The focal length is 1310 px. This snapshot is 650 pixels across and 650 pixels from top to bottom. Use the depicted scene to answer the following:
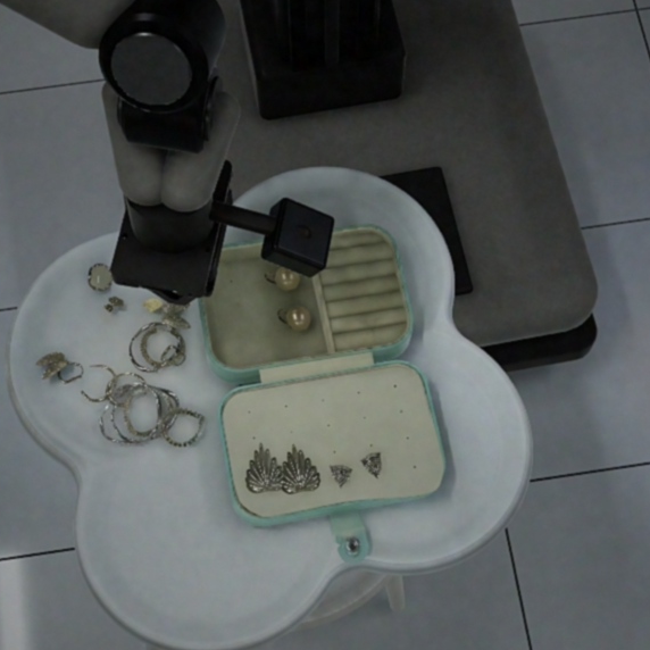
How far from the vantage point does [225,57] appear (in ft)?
4.778

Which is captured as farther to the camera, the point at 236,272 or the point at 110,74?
the point at 236,272

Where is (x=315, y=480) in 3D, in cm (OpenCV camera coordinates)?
(-0.7, 11.3, 95.4)

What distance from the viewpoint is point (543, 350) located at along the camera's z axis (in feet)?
4.662

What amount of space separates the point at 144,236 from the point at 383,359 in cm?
23.3

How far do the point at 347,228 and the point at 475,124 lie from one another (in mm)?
438

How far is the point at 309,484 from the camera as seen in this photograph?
95.2cm

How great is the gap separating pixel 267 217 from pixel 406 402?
0.195m

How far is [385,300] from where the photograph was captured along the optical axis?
3.327 ft

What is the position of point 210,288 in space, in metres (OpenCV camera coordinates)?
(-0.079, -0.026, 0.909)

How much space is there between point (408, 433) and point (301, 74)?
20.32 inches

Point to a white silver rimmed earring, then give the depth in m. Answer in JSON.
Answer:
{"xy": [101, 273], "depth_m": 1.035}

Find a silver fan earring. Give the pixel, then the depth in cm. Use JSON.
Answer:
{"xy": [264, 481], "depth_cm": 95.2}

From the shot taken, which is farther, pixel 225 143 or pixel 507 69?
pixel 507 69

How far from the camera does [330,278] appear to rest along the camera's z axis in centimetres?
102.0

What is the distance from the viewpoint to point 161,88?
2.453ft

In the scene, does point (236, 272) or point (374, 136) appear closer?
point (236, 272)

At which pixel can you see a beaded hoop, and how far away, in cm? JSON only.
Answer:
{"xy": [185, 411], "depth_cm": 99.5}

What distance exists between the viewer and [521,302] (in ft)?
4.410

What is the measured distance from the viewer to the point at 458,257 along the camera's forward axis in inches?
53.18
